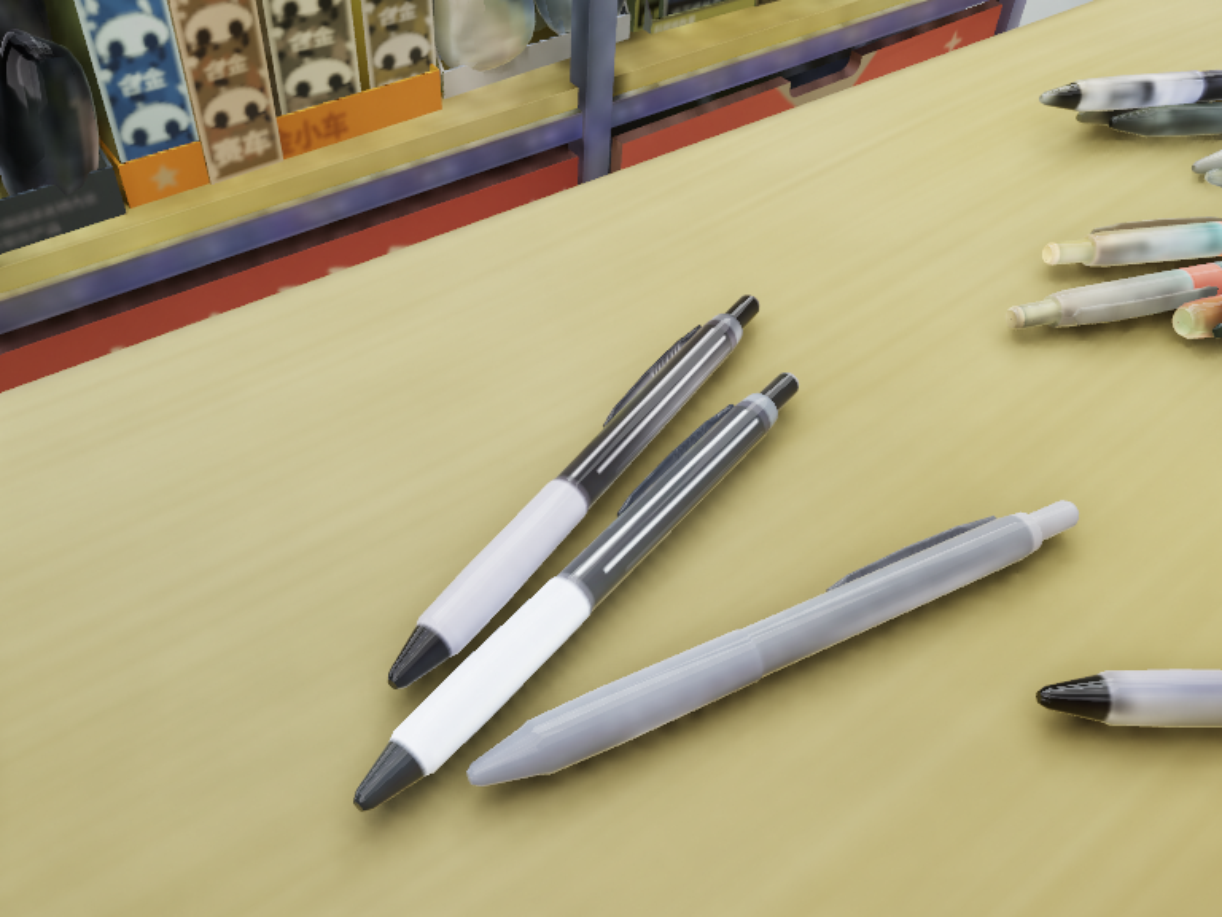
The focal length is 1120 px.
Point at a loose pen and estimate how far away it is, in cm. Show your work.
Location: (1114, 707)
Opposite edges: (1128, 670), (1128, 725)
Span in the image = 725 − 670 = 55 px
True span ≈ 1.0 cm
Depth = focal length × true span / span in the image = 1120 × 1.0 / 55 = 20.4 cm
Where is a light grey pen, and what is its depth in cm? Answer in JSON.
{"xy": [678, 675], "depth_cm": 20.6}
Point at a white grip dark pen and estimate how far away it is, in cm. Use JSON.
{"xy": [546, 618], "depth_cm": 21.4}
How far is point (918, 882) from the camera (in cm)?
19.2
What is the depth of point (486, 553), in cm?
22.5
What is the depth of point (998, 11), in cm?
155.4
